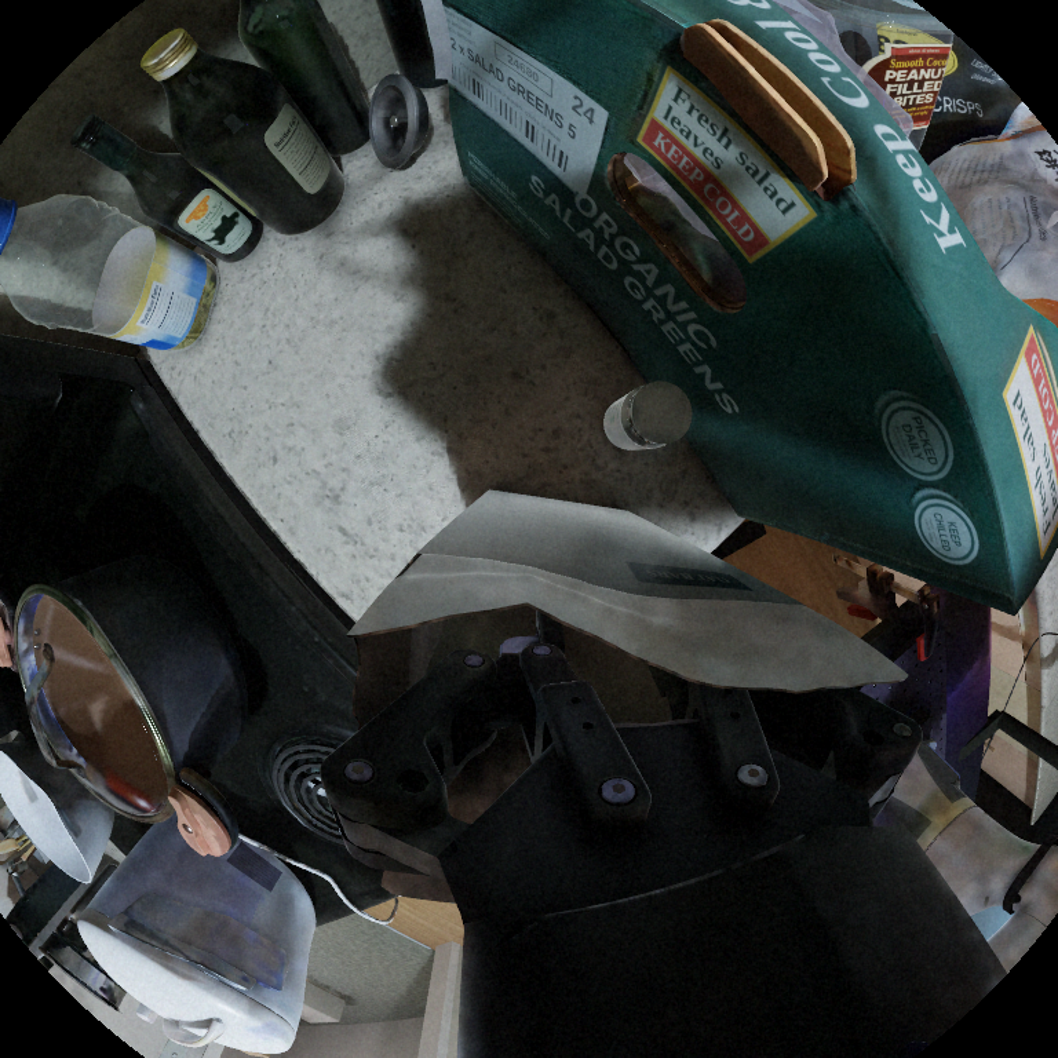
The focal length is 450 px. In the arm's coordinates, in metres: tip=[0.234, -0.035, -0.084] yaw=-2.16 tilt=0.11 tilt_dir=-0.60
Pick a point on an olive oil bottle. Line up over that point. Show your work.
Olive oil bottle: at (261, 168)
Where the gripper would land: (596, 615)
Error right in the picture ≈ -0.232 m
Error up in the picture ≈ 0.288 m
Picture right, in the arm's axes = (cos(yaw), sin(yaw)) = (cos(-2.16), sin(-2.16)) = (-0.556, -0.831)
Picture up, in the arm's axes = (-sin(yaw), cos(yaw)) = (0.831, -0.556)
Move = error right * picture right + error up * picture up = -0.232 * (-0.556, -0.831) + 0.288 * (0.831, -0.556) = (0.368, 0.033) m
Goal = tip + move = (0.234, -0.035) + (0.368, 0.033) = (0.602, -0.002) m
Distance to move = sqrt(0.368^2 + 0.033^2) = 0.369 m
Already lined up (within 0.02 m)? 0.369 >= 0.02, so no
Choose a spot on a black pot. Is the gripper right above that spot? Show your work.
Black pot: at (159, 605)
Where the gripper would land: (596, 615)
Error right in the picture ≈ -0.317 m
Error up in the picture ≈ -0.048 m (measured parallel to the ground, though from here the point appears above the landing spot)
Picture right, in the arm's axes = (cos(yaw), sin(yaw)) = (cos(-2.16), sin(-2.16)) = (-0.556, -0.831)
Picture up, in the arm's axes = (-sin(yaw), cos(yaw)) = (0.831, -0.556)
Move = error right * picture right + error up * picture up = -0.317 * (-0.556, -0.831) + (-0.048) * (0.831, -0.556) = (0.136, 0.290) m
Goal = tip + move = (0.234, -0.035) + (0.136, 0.290) = (0.370, 0.255) m
Distance to move = sqrt(0.136^2 + 0.290^2) = 0.320 m
Lined up (within 0.02 m)? 0.320 >= 0.02, so no
